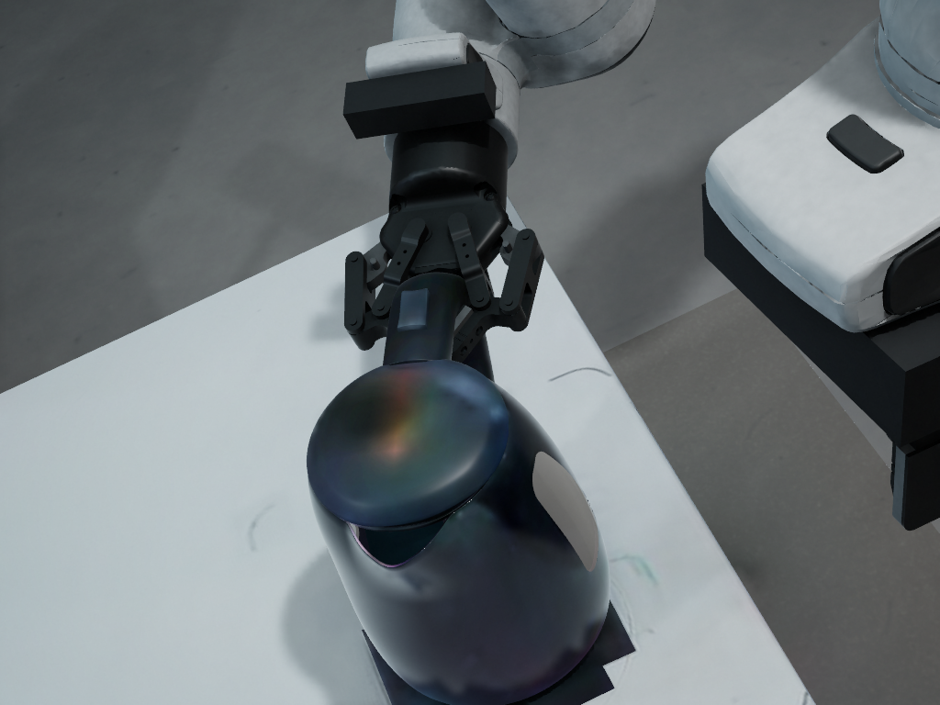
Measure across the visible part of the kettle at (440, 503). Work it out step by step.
Real span ≈ 14.3 cm
Endpoints: (334, 564), (553, 440)
Span in the image = √((553 − 334)² + (564 − 440)²) = 252 px
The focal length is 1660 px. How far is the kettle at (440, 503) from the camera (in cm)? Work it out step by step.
Depth = focal length × real span / span in the image = 1660 × 14.3 / 252 = 94.2 cm
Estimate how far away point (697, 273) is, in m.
2.320
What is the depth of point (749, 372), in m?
2.169
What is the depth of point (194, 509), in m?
1.224
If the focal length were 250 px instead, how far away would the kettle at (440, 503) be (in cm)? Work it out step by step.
Depth = focal length × real span / span in the image = 250 × 14.3 / 252 = 14.2 cm
